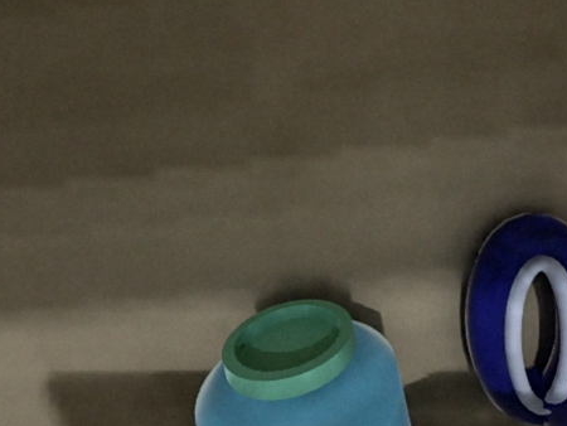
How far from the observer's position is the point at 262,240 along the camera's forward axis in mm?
107

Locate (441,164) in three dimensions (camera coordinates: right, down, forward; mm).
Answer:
(39, -12, 91)

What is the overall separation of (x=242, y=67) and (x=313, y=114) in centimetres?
1.9

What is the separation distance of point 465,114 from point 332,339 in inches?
2.33

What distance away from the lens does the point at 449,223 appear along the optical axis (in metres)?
0.098

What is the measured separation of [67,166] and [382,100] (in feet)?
0.256

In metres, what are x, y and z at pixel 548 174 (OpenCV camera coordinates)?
(0.066, -0.010, 0.089)

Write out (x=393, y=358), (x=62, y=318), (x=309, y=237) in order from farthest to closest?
1. (x=62, y=318)
2. (x=309, y=237)
3. (x=393, y=358)

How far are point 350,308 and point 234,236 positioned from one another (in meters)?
0.040

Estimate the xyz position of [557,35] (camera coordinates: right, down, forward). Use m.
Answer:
(0.059, -0.038, 0.075)

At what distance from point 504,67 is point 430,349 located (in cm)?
8.5

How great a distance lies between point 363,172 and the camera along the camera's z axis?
94 mm

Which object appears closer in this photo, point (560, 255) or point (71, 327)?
point (560, 255)

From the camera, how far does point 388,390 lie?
7.5 cm

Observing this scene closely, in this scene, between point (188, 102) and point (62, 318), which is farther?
point (62, 318)

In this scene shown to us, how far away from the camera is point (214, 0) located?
0.265 feet

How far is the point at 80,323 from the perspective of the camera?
127 millimetres

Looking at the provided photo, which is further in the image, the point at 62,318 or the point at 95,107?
the point at 62,318

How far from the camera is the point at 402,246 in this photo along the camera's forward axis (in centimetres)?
10.3

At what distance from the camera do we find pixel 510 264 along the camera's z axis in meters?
0.089

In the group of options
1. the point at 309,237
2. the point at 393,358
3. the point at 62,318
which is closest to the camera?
the point at 393,358

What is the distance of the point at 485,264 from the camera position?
0.093 meters

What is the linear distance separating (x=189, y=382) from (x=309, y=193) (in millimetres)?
80
